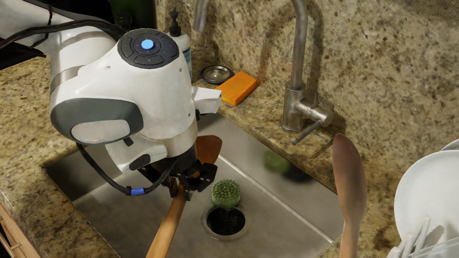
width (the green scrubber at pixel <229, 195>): 6.2 cm
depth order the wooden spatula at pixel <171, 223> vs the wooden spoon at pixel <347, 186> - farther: The wooden spatula
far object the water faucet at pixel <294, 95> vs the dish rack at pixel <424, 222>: The water faucet
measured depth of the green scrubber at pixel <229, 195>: 109.5 cm
